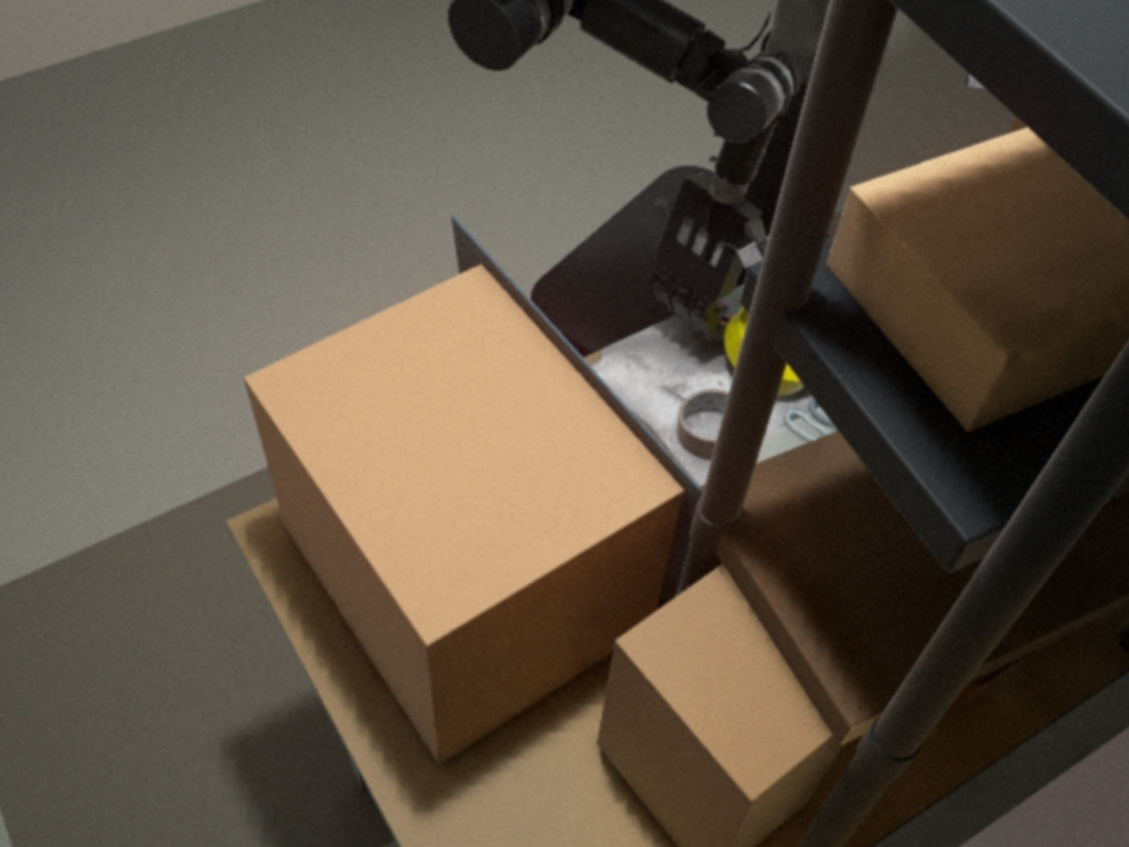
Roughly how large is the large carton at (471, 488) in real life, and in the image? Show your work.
Real size ≈ 46.1 cm
Edge pixels: (362, 321), (587, 667)
Size in pixels = √((587 − 362)² + (667 − 321)²) = 413 px
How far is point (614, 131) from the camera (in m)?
3.08
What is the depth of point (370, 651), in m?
1.35
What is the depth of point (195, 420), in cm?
248.8
